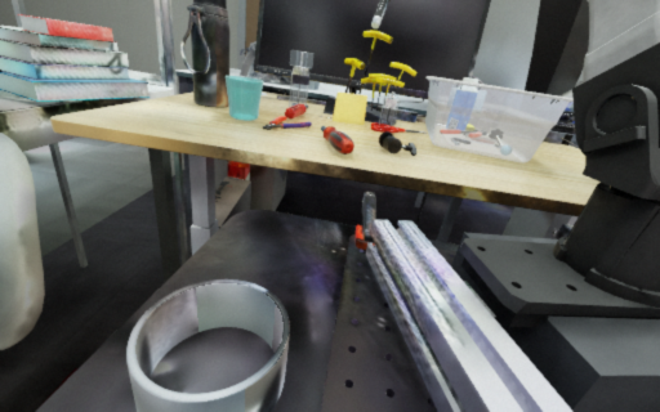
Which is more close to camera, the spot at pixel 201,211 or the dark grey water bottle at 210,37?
dark grey water bottle at 210,37
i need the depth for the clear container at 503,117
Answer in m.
0.607
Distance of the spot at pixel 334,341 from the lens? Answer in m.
0.212
